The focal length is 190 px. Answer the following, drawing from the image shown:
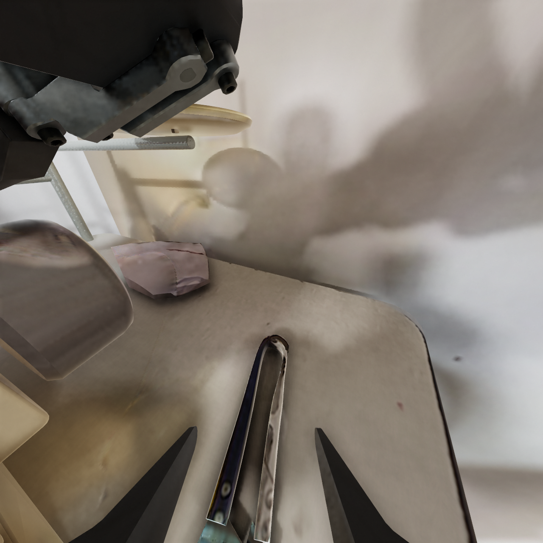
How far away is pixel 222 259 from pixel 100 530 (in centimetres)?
27.1

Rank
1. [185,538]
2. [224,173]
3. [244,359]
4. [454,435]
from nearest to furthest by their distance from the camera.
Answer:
[185,538] < [244,359] < [224,173] < [454,435]

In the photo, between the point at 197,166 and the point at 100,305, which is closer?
the point at 100,305

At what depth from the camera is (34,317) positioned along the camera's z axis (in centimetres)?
6.2

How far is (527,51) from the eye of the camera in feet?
0.347

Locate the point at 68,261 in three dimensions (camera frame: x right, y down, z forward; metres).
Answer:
(-0.076, -0.004, 0.071)

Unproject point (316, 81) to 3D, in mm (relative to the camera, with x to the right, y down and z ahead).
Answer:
(36, -150, 149)

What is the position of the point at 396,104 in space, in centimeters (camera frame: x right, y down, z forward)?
(9.0, -12.1, 13.6)

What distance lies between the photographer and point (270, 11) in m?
0.141

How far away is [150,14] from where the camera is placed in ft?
0.128

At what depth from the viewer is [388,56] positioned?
0.419 ft

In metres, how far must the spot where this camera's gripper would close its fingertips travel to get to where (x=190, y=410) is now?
0.048

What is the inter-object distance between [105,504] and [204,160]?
267mm

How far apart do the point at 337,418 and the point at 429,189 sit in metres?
0.176

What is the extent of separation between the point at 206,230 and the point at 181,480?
0.865 feet

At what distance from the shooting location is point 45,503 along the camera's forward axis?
0.070 meters

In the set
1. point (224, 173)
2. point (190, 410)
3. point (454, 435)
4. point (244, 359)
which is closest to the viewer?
point (190, 410)

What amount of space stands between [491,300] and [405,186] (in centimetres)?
12.9

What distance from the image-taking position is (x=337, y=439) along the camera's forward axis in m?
0.085

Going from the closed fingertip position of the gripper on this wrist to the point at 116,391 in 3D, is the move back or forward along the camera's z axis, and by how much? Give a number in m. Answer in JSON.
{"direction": "forward", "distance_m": 0.037}

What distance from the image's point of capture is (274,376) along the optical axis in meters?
0.109

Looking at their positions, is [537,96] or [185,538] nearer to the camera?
[185,538]

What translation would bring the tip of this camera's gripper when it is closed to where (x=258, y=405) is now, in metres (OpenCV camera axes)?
(-0.001, 0.013, 0.031)

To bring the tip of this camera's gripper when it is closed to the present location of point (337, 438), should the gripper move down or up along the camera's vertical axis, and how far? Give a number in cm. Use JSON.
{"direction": "down", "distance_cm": 2.0}

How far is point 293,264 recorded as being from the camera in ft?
0.791

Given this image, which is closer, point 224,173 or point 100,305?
point 100,305

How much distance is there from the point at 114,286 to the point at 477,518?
65.3cm
